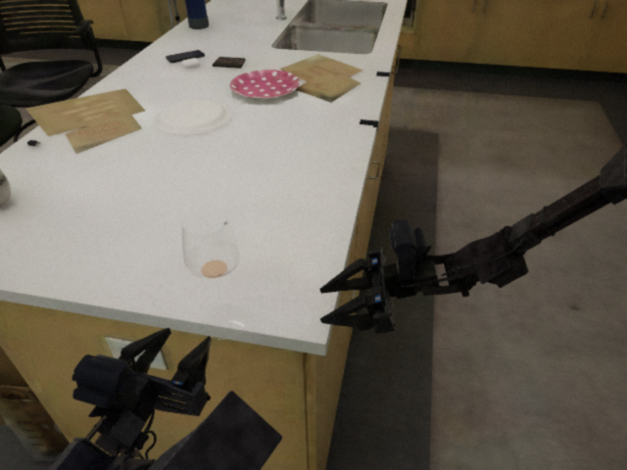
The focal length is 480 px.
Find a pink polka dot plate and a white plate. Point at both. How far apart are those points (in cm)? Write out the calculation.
Pink polka dot plate: pixel (249, 84), depth ≈ 158.8 cm
White plate: pixel (208, 114), depth ≈ 139.0 cm
Gap across the image ≈ 17.5 cm
Depth gap = 158.8 - 139.0 = 19.8 cm
Distance = √(gap across the image² + depth gap²) = √(17.5² + 19.8²) = 26.4 cm
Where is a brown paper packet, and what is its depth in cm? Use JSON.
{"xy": [125, 103], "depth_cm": 148.7}
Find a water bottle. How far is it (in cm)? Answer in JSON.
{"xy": [199, 21], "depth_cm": 202.0}
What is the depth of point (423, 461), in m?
1.54
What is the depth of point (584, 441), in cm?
158.7
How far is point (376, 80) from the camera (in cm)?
160.9
